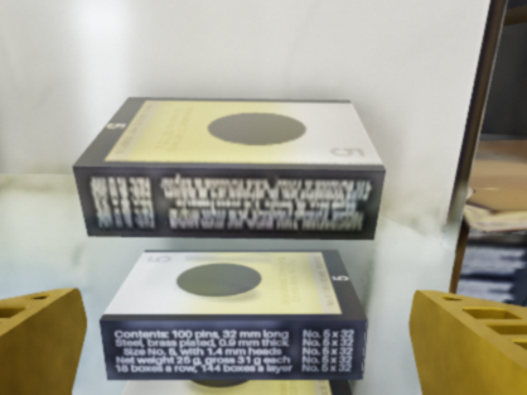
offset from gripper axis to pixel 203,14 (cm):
1.3 to the left / 7.7 up
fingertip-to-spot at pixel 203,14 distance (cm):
8.8
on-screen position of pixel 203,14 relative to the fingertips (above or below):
above
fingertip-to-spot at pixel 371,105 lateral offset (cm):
3.8 to the right
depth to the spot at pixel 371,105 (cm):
14.8
